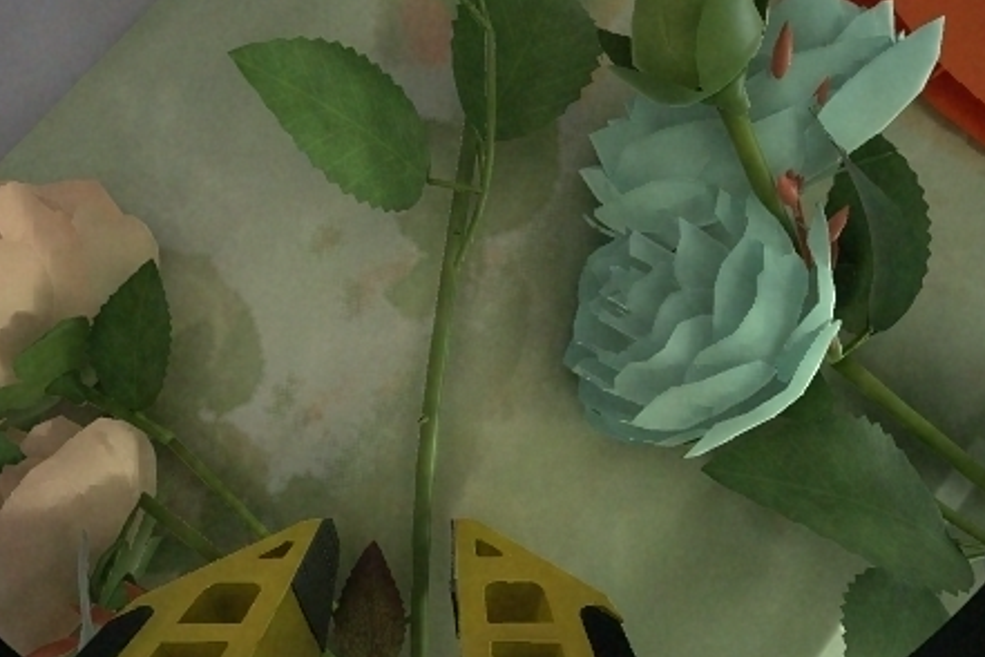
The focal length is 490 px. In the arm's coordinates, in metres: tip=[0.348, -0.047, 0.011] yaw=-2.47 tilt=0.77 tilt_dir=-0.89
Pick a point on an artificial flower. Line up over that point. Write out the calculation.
Artificial flower: at (510, 86)
Going straight down, the gripper lands at: (413, 508)
Error right in the picture ≈ 0.028 m
Error up in the picture ≈ 0.113 m
Picture right, in the arm's axes = (cos(yaw), sin(yaw)) = (cos(-2.47), sin(-2.47)) = (-0.783, -0.622)
Picture up, in the arm's axes = (-sin(yaw), cos(yaw)) = (0.622, -0.783)
Move = error right × picture right + error up × picture up = 0.028 × (-0.783, -0.622) + 0.113 × (0.622, -0.783) = (0.048, -0.106) m
Target = tip + move = (0.348, -0.047) + (0.048, -0.106) = (0.396, -0.153) m
Distance to move = √(0.048² + (-0.106)²) = 0.116 m
Lined up already (within 0.02 m)? 0.116 ≥ 0.02, so no
